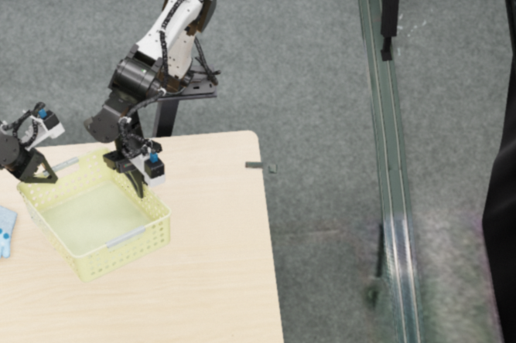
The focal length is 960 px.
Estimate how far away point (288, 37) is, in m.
3.008
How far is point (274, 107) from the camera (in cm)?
296.0
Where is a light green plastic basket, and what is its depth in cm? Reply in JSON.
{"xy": [100, 216], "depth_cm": 193.9}
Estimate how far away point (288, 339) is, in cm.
281.6
